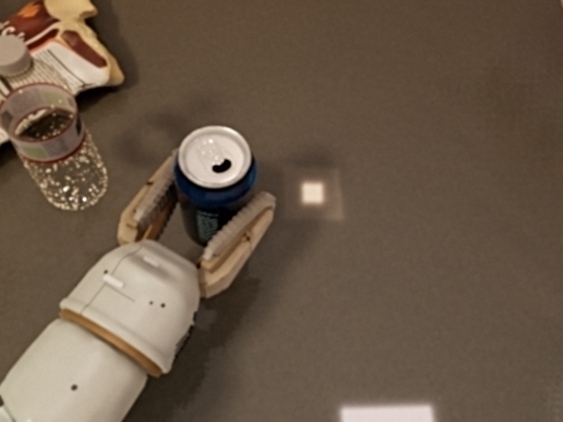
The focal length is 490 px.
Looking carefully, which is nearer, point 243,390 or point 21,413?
point 21,413

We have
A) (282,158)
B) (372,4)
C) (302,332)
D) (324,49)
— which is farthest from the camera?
(372,4)

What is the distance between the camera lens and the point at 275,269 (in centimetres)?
51.7

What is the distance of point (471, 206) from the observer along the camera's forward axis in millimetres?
577

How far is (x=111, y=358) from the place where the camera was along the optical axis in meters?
0.320

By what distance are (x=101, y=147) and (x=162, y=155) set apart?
0.227 feet

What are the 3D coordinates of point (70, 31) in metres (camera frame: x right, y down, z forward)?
(-0.242, -0.206, 0.570)

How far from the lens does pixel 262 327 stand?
487 millimetres

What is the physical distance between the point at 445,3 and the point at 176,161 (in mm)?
566

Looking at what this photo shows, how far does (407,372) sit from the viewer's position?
0.480m

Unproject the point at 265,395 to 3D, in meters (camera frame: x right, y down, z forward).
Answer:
(-0.015, 0.173, 0.458)

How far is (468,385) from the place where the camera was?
480 mm

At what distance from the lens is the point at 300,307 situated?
50.0 centimetres

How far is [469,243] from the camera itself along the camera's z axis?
554 millimetres

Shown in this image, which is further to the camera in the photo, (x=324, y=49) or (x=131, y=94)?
(x=324, y=49)

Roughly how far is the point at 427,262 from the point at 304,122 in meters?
0.226

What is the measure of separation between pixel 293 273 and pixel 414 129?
0.841 feet

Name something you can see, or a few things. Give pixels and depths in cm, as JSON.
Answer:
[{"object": "dark blue soda can", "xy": [210, 203], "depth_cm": 37.6}, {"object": "water bottle", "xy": [43, 104], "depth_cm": 38.3}]
